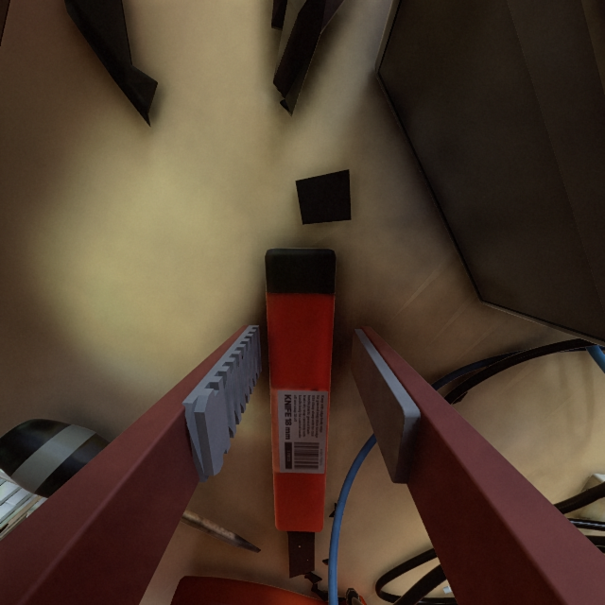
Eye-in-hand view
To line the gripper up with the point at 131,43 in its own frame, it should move 6 cm left and 11 cm up.
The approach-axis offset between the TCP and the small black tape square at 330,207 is 1 cm.
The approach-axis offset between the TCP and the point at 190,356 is 1 cm.
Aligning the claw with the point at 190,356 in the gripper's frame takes 6 cm left and 1 cm down.
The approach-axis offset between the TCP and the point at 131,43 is 1 cm.
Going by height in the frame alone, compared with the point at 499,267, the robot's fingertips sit lower.
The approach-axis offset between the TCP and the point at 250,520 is 1 cm.
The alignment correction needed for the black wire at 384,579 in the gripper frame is 5 cm right and 17 cm down.
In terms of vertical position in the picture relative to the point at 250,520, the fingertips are further up.
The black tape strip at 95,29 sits 13 cm from the gripper's fingertips.
